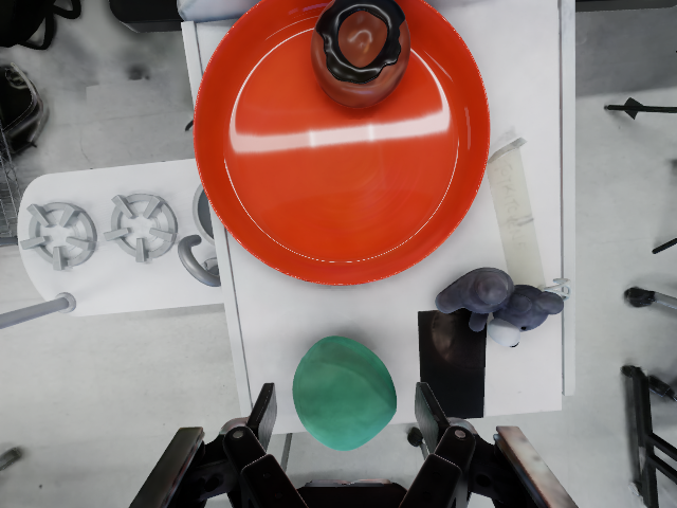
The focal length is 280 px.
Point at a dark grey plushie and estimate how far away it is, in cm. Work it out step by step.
Location: (510, 306)
Endpoints: (496, 342), (506, 274)
Span in the image = √((506 - 496)² + (342 - 274)²) = 69 px
True span ≈ 4.5 cm
Distance = focal length · true span / span in the image = 280 · 4.5 / 69 = 18.3 cm
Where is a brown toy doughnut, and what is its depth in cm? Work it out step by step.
Location: (376, 59)
Endpoints: (310, 54), (410, 54)
Span in the image = 410 - 310 = 100 px
True span ≈ 5.8 cm
Distance = focal length · true span / span in the image = 280 · 5.8 / 100 = 16.2 cm
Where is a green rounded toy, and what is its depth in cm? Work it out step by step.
Location: (353, 403)
Endpoints: (304, 355), (380, 431)
Span in the image = √((380 - 304)² + (431 - 355)²) = 107 px
True span ≈ 6.2 cm
Distance = focal length · true span / span in the image = 280 · 6.2 / 107 = 16.2 cm
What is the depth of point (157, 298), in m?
0.595
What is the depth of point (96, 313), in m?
0.600
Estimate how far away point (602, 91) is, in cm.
95.5
